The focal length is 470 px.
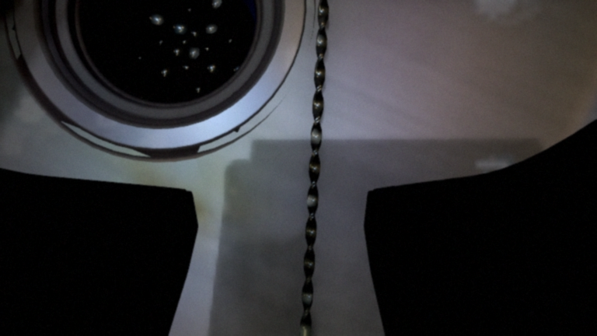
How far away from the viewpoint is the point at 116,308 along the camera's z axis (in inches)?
2.62

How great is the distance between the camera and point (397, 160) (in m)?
0.173

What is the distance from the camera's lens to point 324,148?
0.173 meters

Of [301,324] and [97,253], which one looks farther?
[301,324]

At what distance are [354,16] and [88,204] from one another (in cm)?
14.0

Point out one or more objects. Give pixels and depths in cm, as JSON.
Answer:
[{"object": "silver bar spoon", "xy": [324, 8], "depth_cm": 17.0}]

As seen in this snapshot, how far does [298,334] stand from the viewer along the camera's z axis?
0.171 m

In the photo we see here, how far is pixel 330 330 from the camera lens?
0.171 metres

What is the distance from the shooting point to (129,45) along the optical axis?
224 mm

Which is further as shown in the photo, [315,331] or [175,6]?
[175,6]

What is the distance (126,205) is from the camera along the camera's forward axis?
6.9 centimetres

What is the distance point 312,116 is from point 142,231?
0.350ft

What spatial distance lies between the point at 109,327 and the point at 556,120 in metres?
0.166

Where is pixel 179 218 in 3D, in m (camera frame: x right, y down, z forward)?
(-0.024, 0.010, 0.096)

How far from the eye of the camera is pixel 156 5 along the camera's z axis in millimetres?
225

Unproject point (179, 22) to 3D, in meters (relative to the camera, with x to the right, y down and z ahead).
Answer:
(-0.056, -0.069, 0.224)

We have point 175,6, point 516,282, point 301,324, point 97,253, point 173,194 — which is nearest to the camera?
point 516,282

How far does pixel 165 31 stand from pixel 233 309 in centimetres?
13.4
